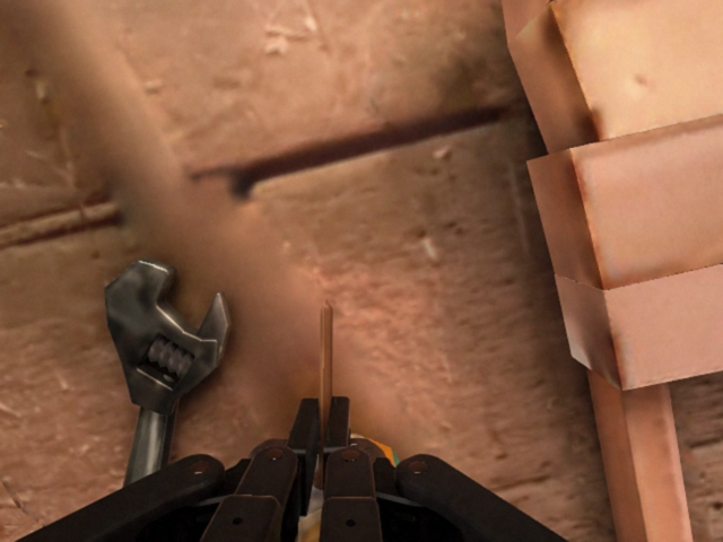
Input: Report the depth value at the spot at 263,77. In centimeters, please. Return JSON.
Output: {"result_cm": 18.7}
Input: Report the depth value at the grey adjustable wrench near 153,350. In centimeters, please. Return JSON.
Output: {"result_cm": 19.3}
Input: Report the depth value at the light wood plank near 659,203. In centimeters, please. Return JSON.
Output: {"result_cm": 13.3}
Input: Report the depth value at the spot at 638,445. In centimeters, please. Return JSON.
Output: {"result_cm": 18.1}
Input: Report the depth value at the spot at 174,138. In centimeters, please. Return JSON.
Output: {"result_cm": 19.1}
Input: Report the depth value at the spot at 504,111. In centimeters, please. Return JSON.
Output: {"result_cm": 18.9}
